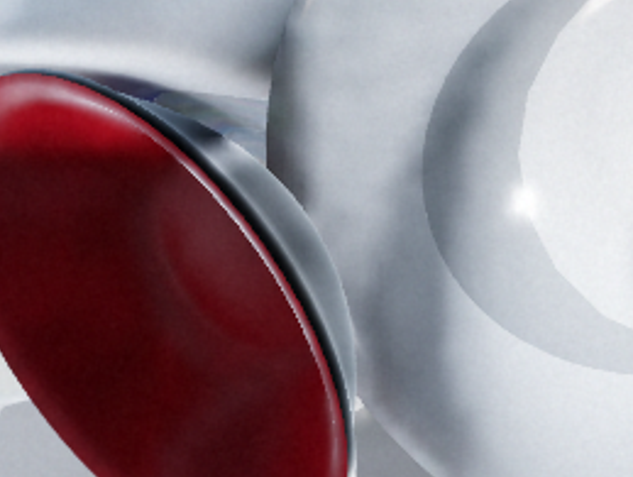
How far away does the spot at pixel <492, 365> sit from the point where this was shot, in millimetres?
187mm.

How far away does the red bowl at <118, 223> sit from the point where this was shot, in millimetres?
187mm.

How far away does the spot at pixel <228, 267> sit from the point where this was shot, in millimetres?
177mm.

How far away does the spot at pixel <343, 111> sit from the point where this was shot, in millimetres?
164mm.

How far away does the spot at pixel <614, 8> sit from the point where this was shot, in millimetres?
168mm.

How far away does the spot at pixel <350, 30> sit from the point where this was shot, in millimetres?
153mm.

